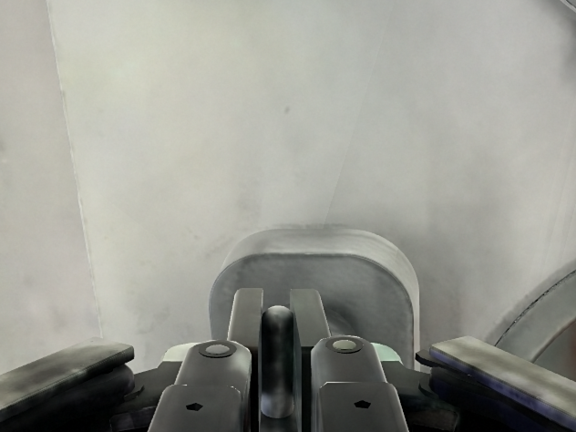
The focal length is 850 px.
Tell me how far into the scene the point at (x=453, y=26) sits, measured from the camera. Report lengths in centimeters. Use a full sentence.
From where the picture was taken, the point at (x=453, y=26) is about 21.3 cm away.
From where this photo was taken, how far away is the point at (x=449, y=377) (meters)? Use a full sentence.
The distance from the camera to the point at (x=449, y=377) is 0.142 m.
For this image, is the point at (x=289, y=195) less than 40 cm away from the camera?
yes
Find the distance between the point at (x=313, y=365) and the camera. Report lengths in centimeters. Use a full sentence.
The point at (x=313, y=365) sits 14.5 cm from the camera.
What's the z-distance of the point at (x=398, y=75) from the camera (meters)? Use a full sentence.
The range from the camera to the point at (x=398, y=75) is 0.220 m.
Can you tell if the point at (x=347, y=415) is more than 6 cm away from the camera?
yes
